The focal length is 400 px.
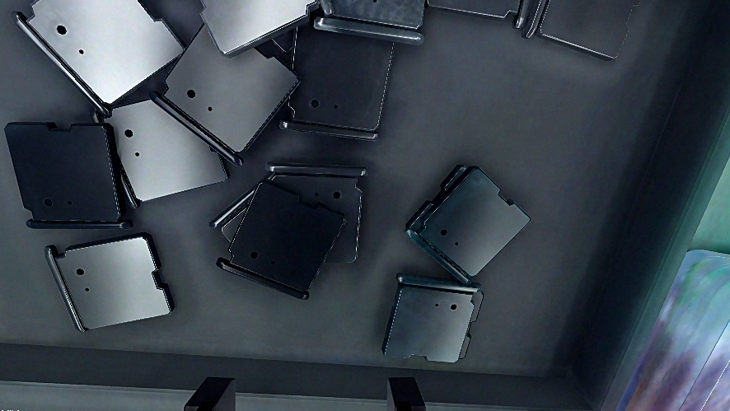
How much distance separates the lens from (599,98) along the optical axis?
7.01 inches

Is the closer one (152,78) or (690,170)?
(152,78)

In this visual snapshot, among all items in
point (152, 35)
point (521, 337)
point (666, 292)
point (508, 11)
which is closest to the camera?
point (152, 35)

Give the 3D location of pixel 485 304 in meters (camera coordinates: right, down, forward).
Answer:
(0.058, 0.048, 0.199)

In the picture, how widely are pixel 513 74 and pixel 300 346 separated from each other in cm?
15.3

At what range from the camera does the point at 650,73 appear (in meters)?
0.18

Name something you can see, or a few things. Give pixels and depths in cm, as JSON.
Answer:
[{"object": "flat squarish plate", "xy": [67, 154], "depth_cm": 14.4}]

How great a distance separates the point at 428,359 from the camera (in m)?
0.19

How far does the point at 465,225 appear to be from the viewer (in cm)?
17.5

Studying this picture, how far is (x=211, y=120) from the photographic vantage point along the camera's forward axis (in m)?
0.14

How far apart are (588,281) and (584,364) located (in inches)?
1.70

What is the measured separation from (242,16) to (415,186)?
0.09 meters

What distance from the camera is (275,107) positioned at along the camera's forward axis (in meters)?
0.15

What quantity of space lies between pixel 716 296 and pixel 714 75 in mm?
100

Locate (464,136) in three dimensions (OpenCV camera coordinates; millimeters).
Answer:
(42, -29, 173)

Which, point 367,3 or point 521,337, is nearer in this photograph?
point 367,3

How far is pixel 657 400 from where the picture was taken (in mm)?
209

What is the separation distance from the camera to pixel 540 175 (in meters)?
0.18
